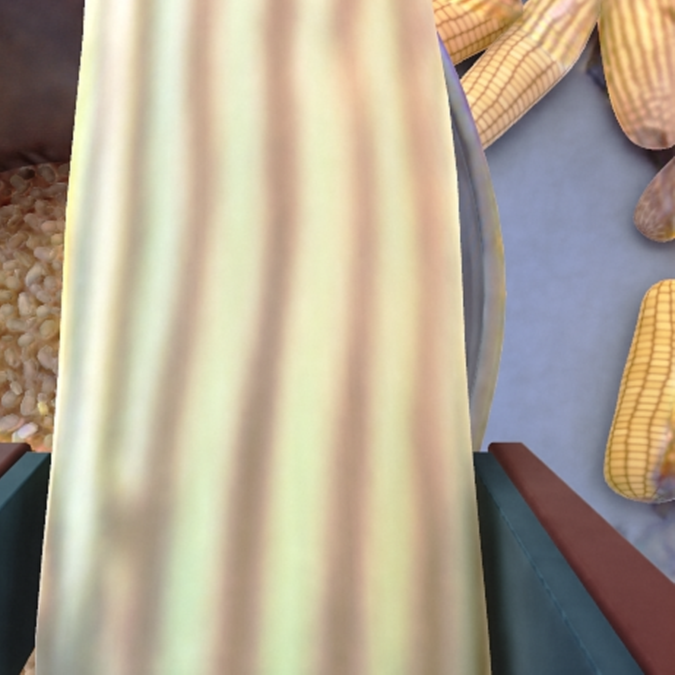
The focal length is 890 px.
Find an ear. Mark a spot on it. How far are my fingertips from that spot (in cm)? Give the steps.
Where the fingertips would meet: at (260, 521), depth ≈ 10.9 cm
Ear: at (500, 104), depth ≈ 56.1 cm
Ahead = object depth − fingertip depth = 56.1 − 10.9 = 45.2 cm
Right of the fingertips ≈ 13.0 cm
Down from the fingertips ≈ -15.1 cm
Total distance = √(ahead² + right² + down²) = √(45.2² + 13.0² + (-15.1)²) = 49.4 cm
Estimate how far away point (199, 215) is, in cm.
9.2
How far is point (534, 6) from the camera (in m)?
0.583
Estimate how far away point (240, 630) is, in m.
0.077
